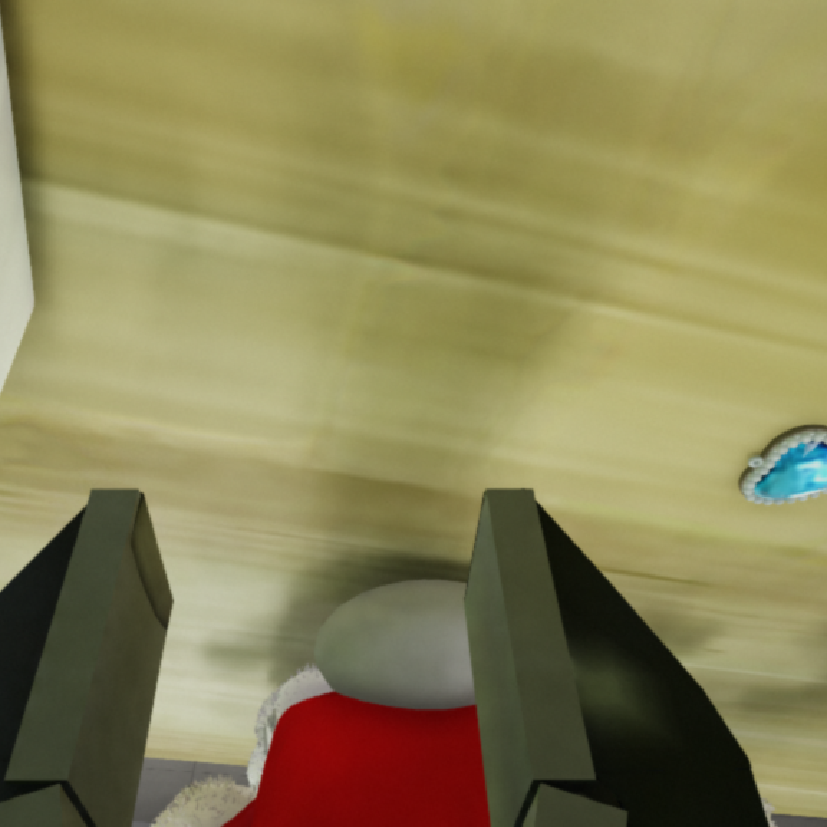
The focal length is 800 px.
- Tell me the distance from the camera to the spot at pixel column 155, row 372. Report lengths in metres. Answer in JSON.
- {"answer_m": 0.213}
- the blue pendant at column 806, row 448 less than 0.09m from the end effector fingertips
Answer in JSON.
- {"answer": false}
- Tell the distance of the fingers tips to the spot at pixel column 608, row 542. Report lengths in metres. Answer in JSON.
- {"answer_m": 0.186}
